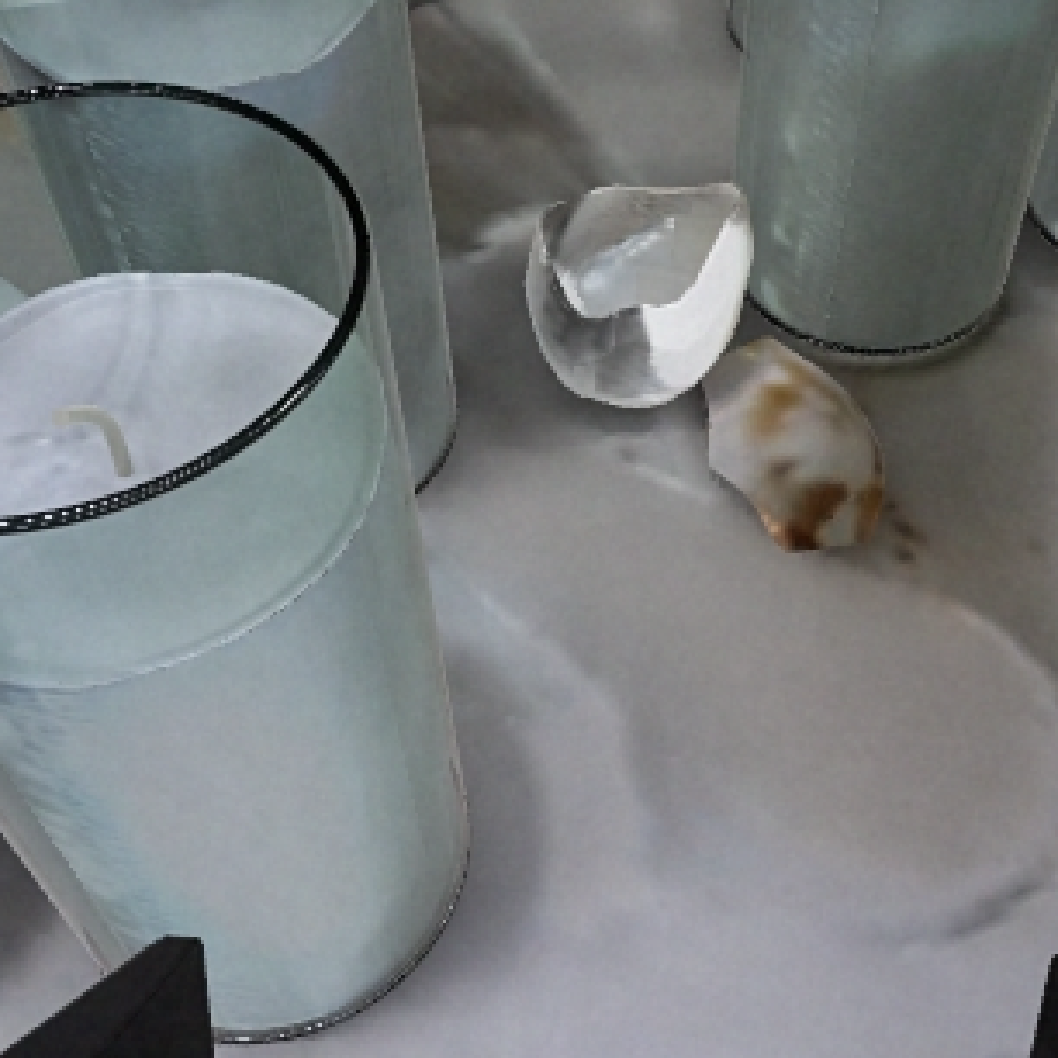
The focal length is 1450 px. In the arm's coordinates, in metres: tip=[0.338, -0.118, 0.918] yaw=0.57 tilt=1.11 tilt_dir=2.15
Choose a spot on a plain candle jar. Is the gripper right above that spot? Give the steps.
Plain candle jar: pixel (95, 541)
Going straight down, the gripper lands: below the image
Gap right in the image ≈ -0.051 m
Gap up in the image ≈ 0.040 m
Image right, in the arm's axes = (cos(yaw), sin(yaw)) = (cos(0.57), sin(0.57)) = (0.842, 0.540)
Image up, in the arm's axes = (-sin(yaw), cos(yaw)) = (-0.540, 0.842)
Move = gap right × image right + gap up × image up = -0.051 × (0.842, 0.540) + 0.040 × (-0.540, 0.842) = (-0.065, 0.006) m
New position = tip + move = (0.338, -0.118) + (-0.065, 0.006) = (0.273, -0.112) m
Distance to move = √((-0.065)² + 0.006²) = 0.065 m
Lined up (within 0.02 m)? 0.065 ≥ 0.02, so no
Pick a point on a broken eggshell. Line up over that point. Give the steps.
Broken eggshell: pixel (620, 261)
Going straight down, the gripper lands: below the image
Gap right in the image ≈ -0.011 m
Gap up in the image ≈ 0.218 m
Image right, in the arm's axes = (cos(yaw), sin(yaw)) = (cos(0.57), sin(0.57)) = (0.842, 0.540)
Image up, in the arm's axes = (-sin(yaw), cos(yaw)) = (-0.540, 0.842)
Move = gap right × image right + gap up × image up = -0.011 × (0.842, 0.540) + 0.218 × (-0.540, 0.842) = (-0.127, 0.178) m
New position = tip + move = (0.338, -0.118) + (-0.127, 0.178) = (0.211, 0.060) m
Distance to move = √((-0.127)² + 0.178²) = 0.219 m
Lined up before the move (within 0.02 m)? 0.219 ≥ 0.02, so no
